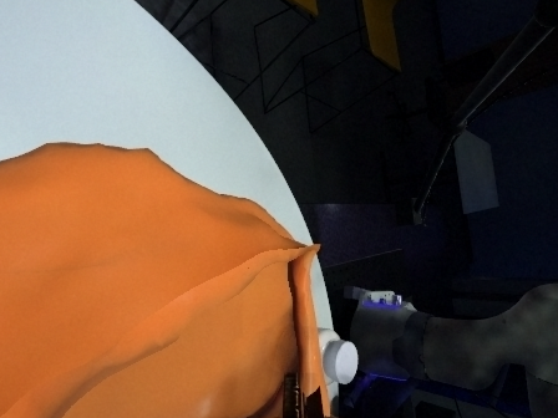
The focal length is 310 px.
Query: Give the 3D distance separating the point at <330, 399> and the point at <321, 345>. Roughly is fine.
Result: 17 centimetres
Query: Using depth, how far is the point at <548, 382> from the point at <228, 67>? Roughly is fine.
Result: 186 centimetres
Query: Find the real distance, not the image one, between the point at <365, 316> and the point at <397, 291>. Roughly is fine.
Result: 28 centimetres
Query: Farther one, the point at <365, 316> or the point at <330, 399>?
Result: The point at <365, 316>
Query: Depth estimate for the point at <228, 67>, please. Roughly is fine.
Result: 180 centimetres
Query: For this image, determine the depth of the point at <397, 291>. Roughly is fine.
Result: 85 centimetres
